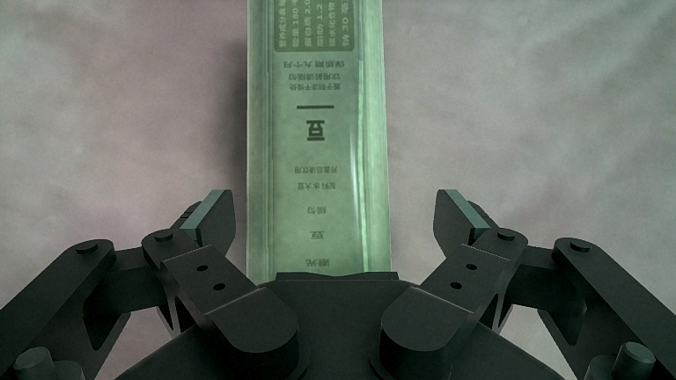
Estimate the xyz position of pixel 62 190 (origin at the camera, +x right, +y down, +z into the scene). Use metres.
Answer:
(-0.146, 0.000, 0.187)

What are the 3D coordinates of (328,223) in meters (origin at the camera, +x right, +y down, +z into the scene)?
(-0.003, 0.012, 0.129)

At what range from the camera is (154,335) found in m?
0.181

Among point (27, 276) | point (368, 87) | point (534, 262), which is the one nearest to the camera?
point (534, 262)

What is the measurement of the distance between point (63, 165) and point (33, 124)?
1.13 inches

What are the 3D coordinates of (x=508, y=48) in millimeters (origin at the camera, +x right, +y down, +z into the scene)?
(96, -80, 200)

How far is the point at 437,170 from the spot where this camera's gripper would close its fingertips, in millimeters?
69

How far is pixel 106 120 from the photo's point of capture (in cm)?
19.2

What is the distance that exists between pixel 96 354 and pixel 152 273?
2.2 centimetres

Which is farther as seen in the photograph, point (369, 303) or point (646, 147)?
point (646, 147)

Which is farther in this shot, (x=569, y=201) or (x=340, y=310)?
(x=569, y=201)

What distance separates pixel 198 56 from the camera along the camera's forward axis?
0.196m

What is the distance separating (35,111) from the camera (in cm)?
19.1

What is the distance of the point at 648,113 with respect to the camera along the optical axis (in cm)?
19.8

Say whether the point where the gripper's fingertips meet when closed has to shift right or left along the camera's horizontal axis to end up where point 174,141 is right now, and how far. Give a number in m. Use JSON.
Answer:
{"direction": "left", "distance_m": 0.087}

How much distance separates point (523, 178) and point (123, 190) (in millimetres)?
215

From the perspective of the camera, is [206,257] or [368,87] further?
[368,87]

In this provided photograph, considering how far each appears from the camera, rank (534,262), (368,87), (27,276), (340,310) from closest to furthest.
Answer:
(340,310) < (534,262) < (368,87) < (27,276)

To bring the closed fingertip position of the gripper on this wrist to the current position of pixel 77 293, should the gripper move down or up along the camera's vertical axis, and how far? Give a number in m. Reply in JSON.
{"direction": "down", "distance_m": 0.017}

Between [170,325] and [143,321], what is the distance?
0.104 metres

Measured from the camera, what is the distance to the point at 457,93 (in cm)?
19.7

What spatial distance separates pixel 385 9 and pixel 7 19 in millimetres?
211

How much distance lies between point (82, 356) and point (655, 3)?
30.9 centimetres

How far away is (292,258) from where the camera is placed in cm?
12.8

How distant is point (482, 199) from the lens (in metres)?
0.191

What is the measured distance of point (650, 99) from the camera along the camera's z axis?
0.199m

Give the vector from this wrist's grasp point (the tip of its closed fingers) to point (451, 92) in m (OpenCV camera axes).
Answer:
(0.064, -0.061, 0.041)
